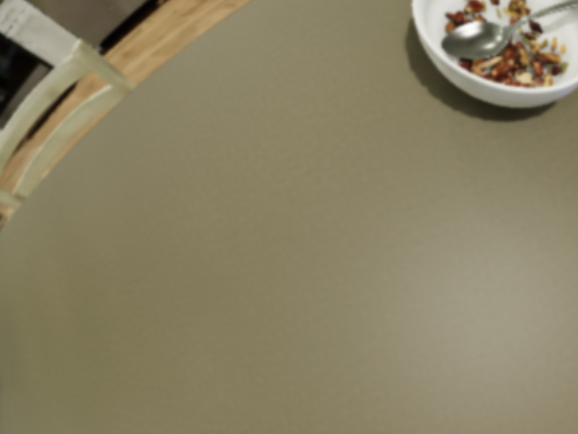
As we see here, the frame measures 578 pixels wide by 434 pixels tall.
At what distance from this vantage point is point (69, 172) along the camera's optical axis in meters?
0.484

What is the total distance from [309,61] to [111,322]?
379mm

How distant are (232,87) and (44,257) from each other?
0.403 metres

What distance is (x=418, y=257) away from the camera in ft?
0.887

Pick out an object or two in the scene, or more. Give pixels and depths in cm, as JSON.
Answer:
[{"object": "silver spoon", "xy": [477, 40], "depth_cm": 25.5}]

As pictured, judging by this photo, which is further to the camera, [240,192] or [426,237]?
[240,192]

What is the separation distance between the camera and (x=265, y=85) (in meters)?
0.361

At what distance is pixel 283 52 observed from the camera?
1.186ft

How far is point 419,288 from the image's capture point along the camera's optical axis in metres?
0.266

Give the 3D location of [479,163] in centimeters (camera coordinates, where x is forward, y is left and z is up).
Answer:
(26.2, -15.6, 4.2)

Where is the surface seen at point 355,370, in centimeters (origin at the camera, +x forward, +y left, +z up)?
(27.3, -5.3, -12.7)

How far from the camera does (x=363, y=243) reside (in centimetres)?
29.0

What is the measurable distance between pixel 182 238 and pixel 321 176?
0.162 metres

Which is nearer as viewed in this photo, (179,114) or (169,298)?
(169,298)

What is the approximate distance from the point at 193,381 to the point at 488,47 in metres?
0.421

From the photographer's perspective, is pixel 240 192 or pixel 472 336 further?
pixel 240 192

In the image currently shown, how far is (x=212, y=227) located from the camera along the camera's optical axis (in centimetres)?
35.3

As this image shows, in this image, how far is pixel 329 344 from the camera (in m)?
0.286
